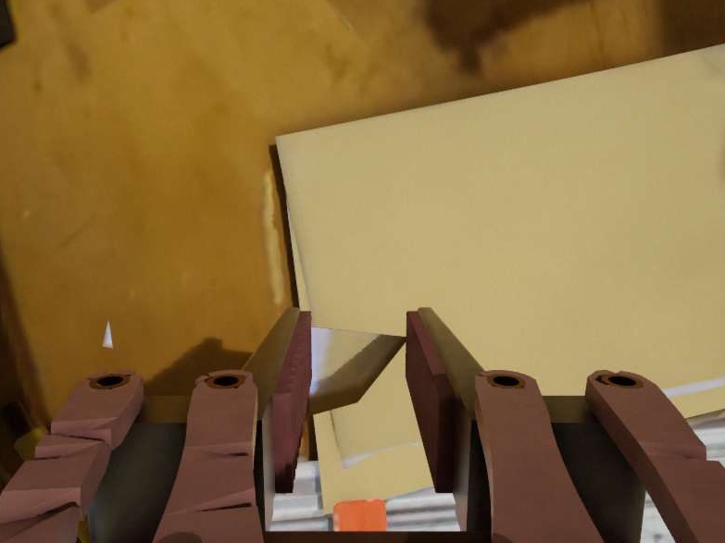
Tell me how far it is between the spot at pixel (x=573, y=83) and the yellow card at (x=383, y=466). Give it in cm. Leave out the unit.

19.2

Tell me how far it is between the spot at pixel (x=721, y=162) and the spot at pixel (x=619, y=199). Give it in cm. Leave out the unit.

4.9

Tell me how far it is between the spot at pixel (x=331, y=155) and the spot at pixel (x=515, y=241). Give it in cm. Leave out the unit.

9.1

